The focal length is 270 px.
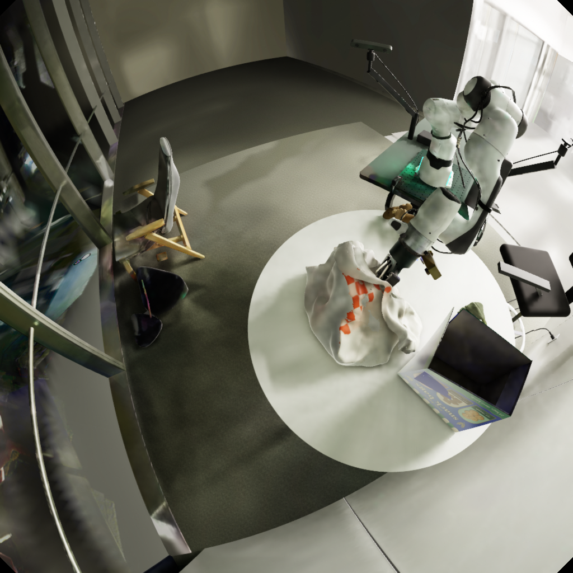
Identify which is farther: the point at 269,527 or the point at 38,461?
the point at 269,527

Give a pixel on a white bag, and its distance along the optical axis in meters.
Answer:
(340,323), 0.659 meters

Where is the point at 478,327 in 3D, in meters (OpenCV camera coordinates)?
(0.438, 0.094, 0.509)

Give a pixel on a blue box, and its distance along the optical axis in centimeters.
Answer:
(447, 371), 65.9 centimeters

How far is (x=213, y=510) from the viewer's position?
1.279 metres

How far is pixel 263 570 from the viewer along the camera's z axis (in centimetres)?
66.4

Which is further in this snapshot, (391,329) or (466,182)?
(466,182)

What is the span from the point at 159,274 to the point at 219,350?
2.555 feet

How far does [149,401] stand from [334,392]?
1.610m

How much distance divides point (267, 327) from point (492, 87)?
933mm

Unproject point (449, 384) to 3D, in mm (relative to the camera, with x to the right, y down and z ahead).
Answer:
(330, 198, 456)

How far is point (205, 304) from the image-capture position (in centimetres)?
207.2

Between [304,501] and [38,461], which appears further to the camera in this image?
[304,501]

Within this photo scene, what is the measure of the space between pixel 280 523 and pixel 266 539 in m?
0.201

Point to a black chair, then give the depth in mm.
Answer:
[548,297], 964 mm

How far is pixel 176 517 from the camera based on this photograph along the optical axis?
1235mm

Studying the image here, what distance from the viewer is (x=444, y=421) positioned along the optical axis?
0.588 meters

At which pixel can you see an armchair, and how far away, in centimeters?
(139, 230), 177.1 centimeters

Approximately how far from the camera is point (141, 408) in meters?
1.649

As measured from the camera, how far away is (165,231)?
196.8 centimetres

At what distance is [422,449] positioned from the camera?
55.9 centimetres
